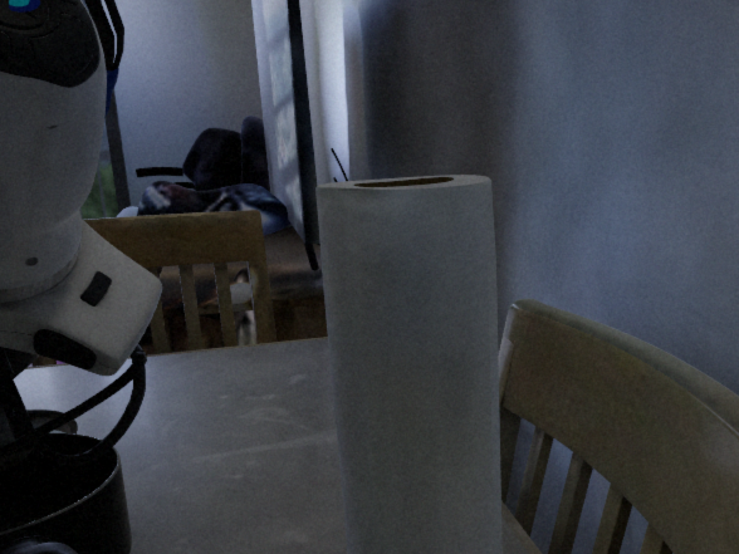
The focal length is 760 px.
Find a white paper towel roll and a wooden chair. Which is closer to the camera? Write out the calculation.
White paper towel roll: at (441, 329), depth ≈ 33.4 cm
Wooden chair: at (164, 233), depth ≈ 140.8 cm
Comparison: 33.4 < 140.8
Answer: white paper towel roll
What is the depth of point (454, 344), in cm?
33.8
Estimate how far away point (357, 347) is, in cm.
34.0
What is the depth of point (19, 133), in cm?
29.3
